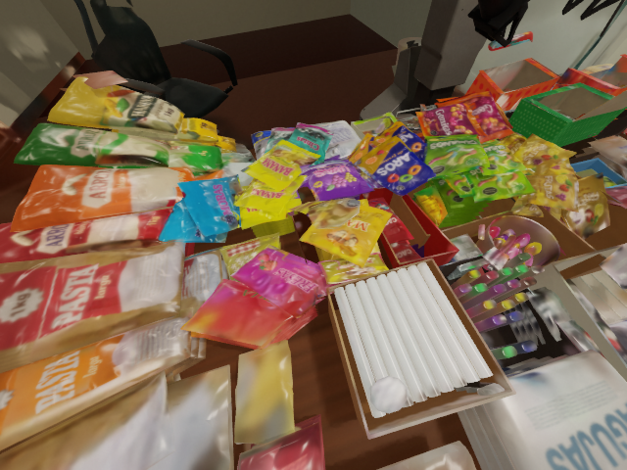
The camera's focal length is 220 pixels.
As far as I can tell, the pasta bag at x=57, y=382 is 29.1 centimeters from the camera.
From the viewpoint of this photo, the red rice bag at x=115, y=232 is 40.5 centimeters away.
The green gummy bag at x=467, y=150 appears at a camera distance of 46.1 centimeters.
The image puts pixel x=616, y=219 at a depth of 41.4 centimeters.
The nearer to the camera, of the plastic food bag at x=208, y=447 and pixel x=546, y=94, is the plastic food bag at x=208, y=447.
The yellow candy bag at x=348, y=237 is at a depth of 36.0 centimeters.
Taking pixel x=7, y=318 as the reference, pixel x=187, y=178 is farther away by 18.0 centimeters.
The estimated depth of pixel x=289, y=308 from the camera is 33.3 centimeters.
